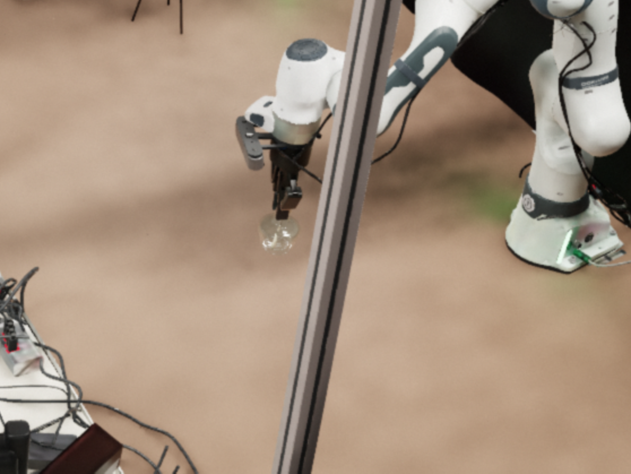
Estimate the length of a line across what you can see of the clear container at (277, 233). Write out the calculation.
Real span ~ 7.6 cm
Endpoints: (260, 236), (300, 230)
Span in pixels = sqrt((300 - 260)**2 + (236 - 230)**2) = 40 px
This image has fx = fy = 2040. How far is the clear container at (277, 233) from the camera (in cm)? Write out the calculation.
Depth = focal length * real span / span in pixels = 2040 * 7.6 / 40 = 387.6 cm
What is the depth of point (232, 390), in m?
3.490
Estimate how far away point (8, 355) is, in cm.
345.5
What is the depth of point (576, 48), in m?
3.586
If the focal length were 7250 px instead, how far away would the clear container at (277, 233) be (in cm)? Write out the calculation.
Depth = focal length * real span / span in pixels = 7250 * 7.6 / 40 = 1377.5 cm
